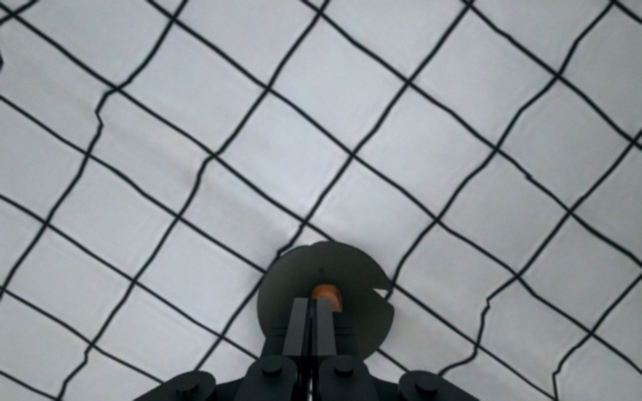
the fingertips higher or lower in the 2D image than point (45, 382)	higher
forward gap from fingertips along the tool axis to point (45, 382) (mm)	33
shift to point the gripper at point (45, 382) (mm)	131 left, then 47 down
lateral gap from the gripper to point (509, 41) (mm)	82 right
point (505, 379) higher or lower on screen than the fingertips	lower
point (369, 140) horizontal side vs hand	right
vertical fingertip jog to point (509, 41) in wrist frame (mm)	110 up
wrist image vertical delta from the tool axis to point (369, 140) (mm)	70 up
